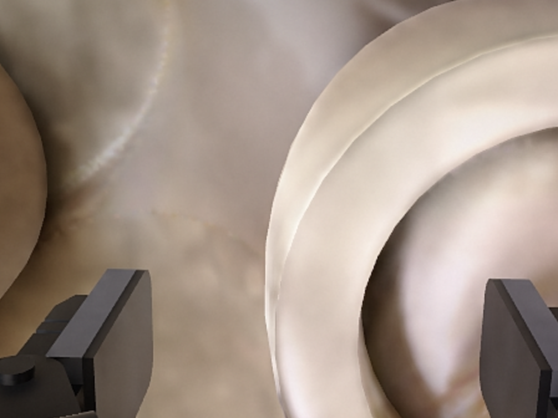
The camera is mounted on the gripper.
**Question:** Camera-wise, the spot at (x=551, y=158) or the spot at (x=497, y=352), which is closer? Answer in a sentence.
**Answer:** The closer one is the spot at (x=497, y=352).

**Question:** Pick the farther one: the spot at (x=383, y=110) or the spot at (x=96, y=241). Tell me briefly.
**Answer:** The spot at (x=96, y=241).

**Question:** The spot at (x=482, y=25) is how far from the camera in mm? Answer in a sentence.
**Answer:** It's roughly 175mm from the lens.

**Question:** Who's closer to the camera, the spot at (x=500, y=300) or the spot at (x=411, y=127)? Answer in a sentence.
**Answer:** The spot at (x=500, y=300) is nearer the lens.

